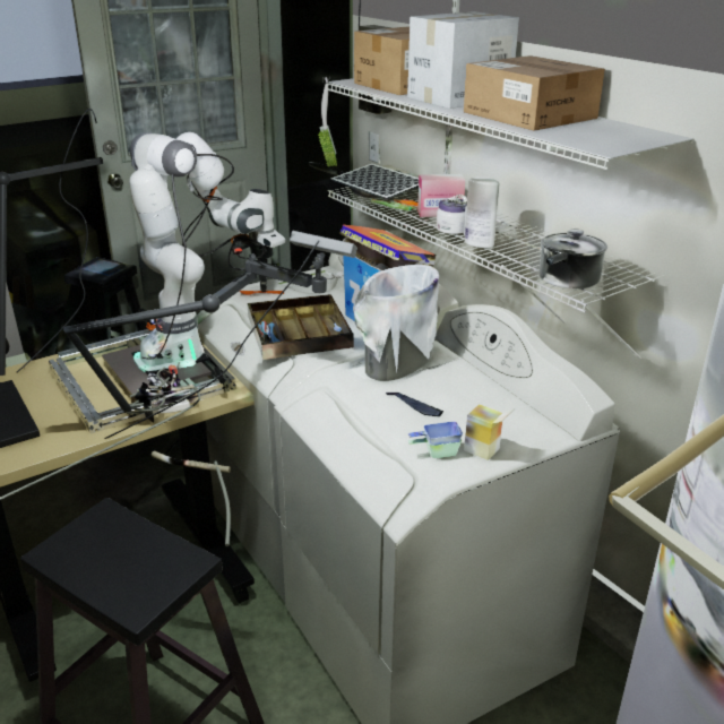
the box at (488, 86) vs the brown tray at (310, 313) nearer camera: the box
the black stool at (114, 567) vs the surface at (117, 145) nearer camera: the black stool at (114, 567)
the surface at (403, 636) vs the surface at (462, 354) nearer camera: the surface at (403, 636)
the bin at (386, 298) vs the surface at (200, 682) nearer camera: the bin at (386, 298)
